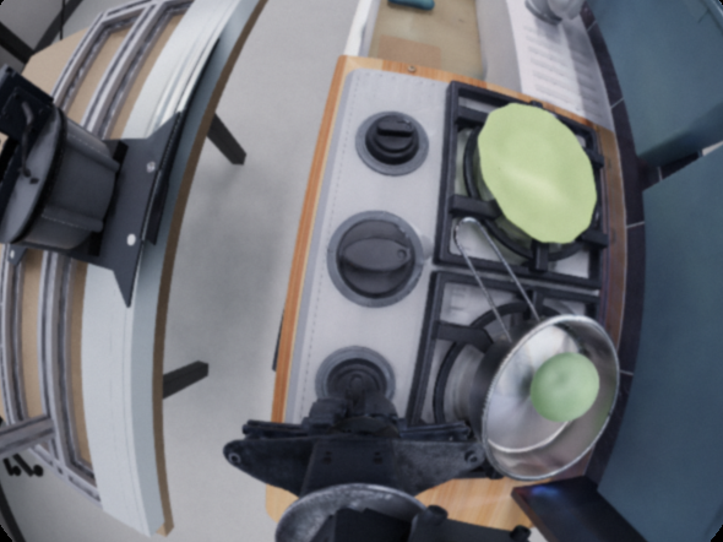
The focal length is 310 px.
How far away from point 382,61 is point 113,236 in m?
0.25

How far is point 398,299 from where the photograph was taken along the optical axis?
0.18 m

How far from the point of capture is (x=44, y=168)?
0.10 meters

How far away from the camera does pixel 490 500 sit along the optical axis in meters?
0.18

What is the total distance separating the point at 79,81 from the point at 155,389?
0.39 m

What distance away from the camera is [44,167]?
3.95 inches

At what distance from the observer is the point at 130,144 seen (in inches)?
7.18

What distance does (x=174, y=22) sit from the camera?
0.23 meters

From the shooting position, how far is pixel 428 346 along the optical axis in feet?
0.56

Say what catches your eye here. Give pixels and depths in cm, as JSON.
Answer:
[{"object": "yellow green plate", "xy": [529, 139], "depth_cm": 17.1}, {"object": "teal capsule", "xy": [423, 1], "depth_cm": 30.1}, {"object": "green pear", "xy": [565, 379], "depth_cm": 12.6}, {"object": "knob", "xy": [374, 244], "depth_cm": 16.4}]

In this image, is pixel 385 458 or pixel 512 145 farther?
pixel 512 145

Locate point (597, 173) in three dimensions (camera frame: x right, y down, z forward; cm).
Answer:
(18.5, -7.5, 18.3)

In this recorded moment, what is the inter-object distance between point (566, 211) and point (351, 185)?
14.3 cm

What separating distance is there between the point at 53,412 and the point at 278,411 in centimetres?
24.9

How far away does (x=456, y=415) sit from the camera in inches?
6.94

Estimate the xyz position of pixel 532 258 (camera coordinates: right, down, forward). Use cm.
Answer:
(10.7, -0.8, 17.2)

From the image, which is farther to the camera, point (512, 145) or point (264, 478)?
point (512, 145)

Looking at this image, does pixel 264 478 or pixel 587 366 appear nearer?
pixel 264 478
